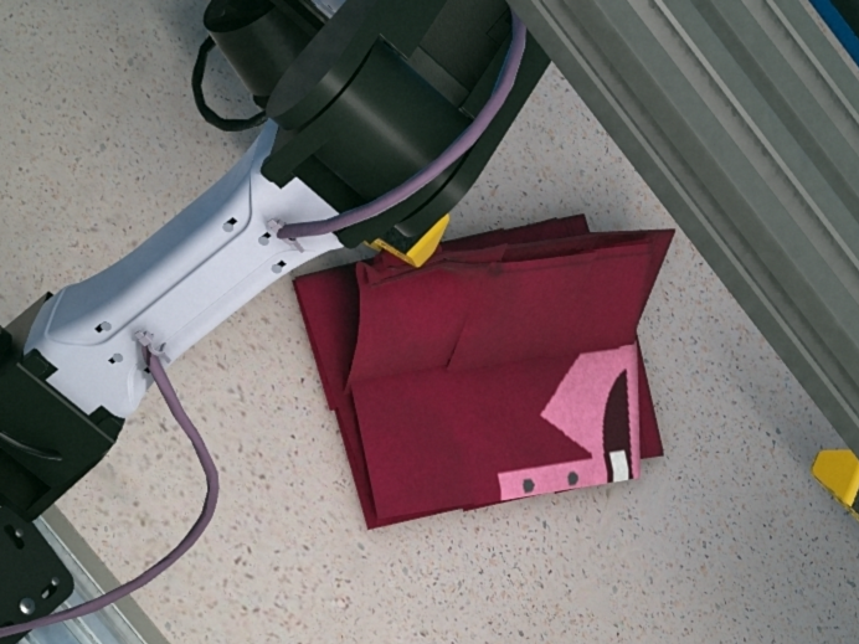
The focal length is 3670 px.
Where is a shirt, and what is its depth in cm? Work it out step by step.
Location: (437, 393)
Endpoints: (479, 233), (529, 497)
Apparent size = √((529 − 479)² + (497 − 233)²) = 269 px
Physical size ≈ 16.6 cm
Depth = focal length × physical size / apparent size = 3670 × 16.6 / 269 = 226.5 cm
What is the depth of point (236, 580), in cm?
209.3
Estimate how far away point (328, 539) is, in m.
2.14
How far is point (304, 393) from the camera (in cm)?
215.4
